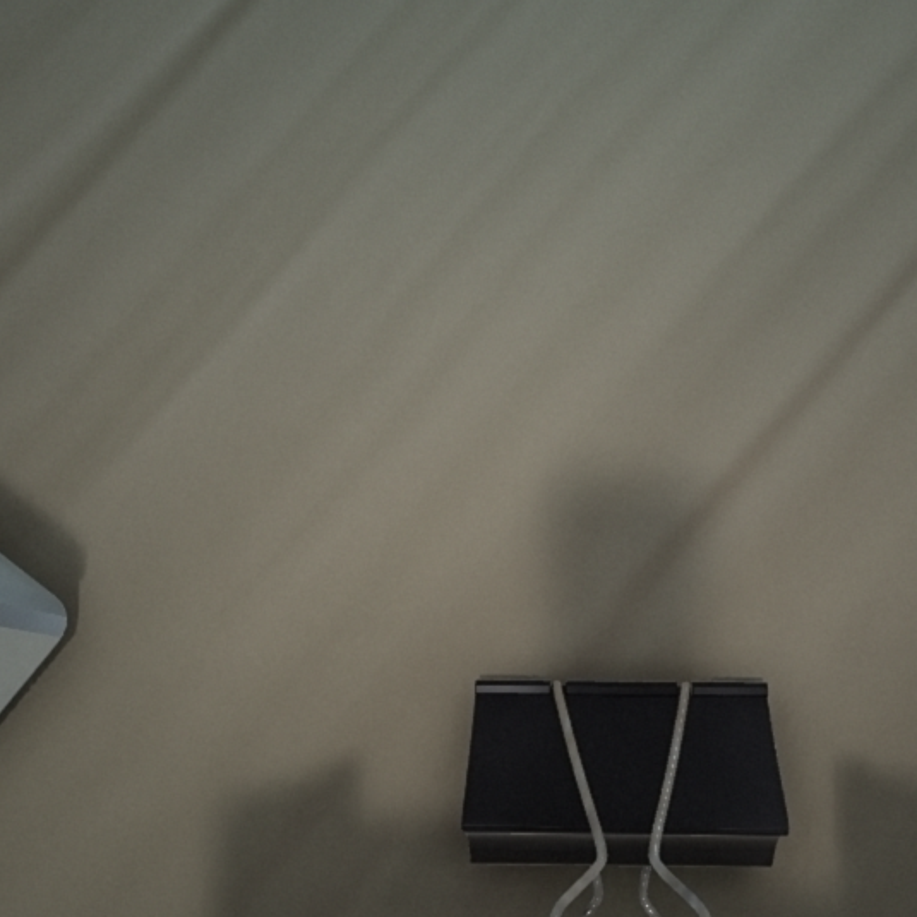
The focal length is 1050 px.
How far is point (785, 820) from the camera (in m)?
0.160
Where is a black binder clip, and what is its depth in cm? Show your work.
Position in the image: (583, 765)
Edges: (468, 839), (777, 842)
Size in the image = √((777 − 468)² + (842 − 839)²) = 309 px
True size ≈ 5.0 cm
Distance from the camera = focal length × true size / size in the image = 1050 × 5.0 / 309 = 17.0 cm
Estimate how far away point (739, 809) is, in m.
0.161
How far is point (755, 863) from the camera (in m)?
0.173
